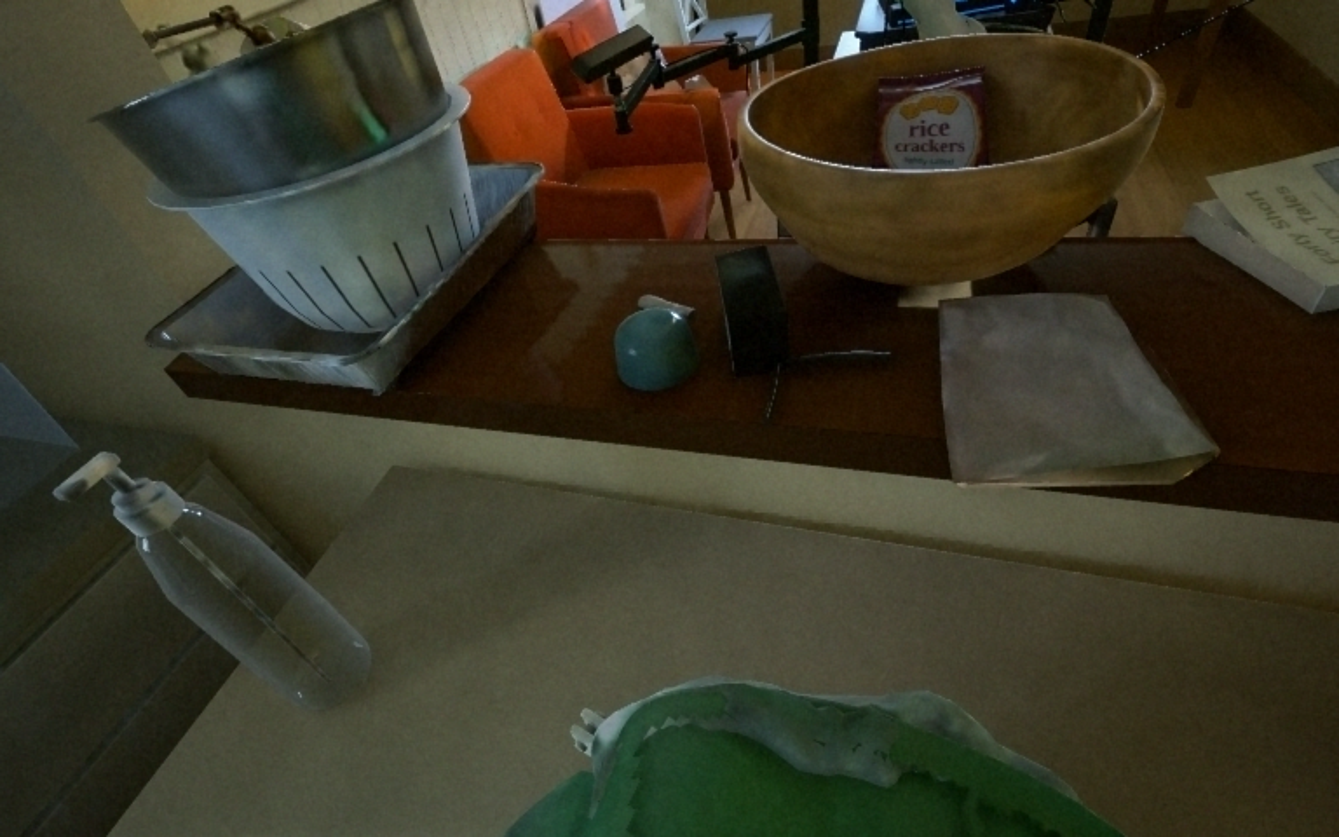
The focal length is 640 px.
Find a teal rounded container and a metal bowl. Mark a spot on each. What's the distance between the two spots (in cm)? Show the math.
Teal rounded container: pixel (652, 344), depth ≈ 45.3 cm
Metal bowl: pixel (394, 77), depth ≈ 45.8 cm
Difference in the image plane ≈ 26.6 cm
Depth difference = 45.8 − 45.3 = 0.5 cm
Total distance = √(difference in the image plane² + depth difference²) = √(26.6² + 0.5²) = 26.6 cm
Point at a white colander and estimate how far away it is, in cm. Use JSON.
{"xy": [333, 225], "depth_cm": 47.1}
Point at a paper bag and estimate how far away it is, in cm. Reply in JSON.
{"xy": [1069, 400], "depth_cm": 38.2}
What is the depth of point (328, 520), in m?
0.887
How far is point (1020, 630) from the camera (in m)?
0.461
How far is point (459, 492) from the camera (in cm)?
65.5
